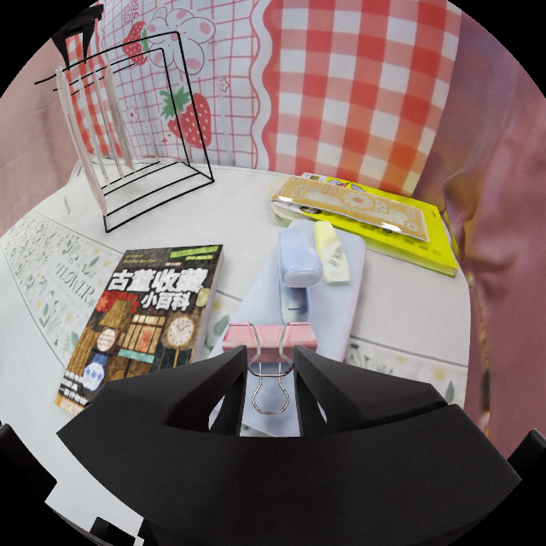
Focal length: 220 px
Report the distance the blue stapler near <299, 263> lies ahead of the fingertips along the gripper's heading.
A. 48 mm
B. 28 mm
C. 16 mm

B

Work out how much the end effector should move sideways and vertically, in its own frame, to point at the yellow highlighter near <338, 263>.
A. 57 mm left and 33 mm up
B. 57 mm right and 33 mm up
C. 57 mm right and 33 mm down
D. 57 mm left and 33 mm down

B

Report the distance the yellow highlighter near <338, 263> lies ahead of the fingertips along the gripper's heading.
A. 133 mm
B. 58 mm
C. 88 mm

C

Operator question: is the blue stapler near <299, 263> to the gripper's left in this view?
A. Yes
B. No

B

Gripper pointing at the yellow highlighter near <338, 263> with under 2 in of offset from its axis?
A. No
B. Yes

A

